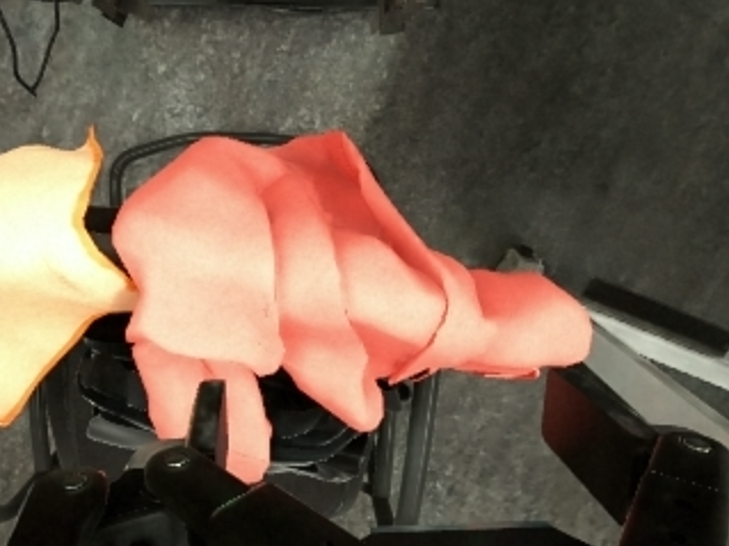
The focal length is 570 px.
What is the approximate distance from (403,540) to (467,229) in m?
1.255

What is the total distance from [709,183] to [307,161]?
3.693 feet

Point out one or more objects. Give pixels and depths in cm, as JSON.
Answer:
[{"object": "coral-pink garment", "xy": [343, 282], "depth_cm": 32.1}]

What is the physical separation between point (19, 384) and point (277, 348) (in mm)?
200

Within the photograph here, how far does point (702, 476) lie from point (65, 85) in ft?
4.276

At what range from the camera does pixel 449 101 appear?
1245mm

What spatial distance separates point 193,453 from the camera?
10.7 cm

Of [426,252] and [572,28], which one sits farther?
[572,28]

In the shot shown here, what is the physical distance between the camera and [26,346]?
38.8 centimetres

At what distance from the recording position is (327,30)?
117.1cm

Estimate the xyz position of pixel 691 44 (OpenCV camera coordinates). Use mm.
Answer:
(616, -450, 1282)

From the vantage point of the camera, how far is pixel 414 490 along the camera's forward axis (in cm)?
69.5

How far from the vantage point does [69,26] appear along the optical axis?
1.092 m

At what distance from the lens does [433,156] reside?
1.272 meters

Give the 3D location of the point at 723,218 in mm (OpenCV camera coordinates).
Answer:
(735, -114, 1395)

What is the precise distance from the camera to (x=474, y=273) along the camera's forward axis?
0.424m
